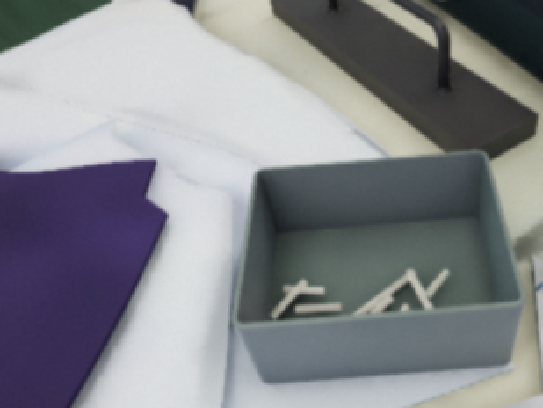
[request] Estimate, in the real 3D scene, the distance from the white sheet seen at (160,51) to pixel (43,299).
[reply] 9.0 in
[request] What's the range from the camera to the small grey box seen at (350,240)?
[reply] 11.3 in
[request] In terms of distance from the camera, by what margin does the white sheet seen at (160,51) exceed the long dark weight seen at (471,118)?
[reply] 5.0 in
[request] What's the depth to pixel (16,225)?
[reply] 12.7 in
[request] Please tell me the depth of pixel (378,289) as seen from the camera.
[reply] 10.3 in
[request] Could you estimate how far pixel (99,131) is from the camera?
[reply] 14.7 in
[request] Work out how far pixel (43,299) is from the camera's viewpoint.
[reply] 11.1 in
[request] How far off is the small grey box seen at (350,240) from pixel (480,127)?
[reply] 4.2 in
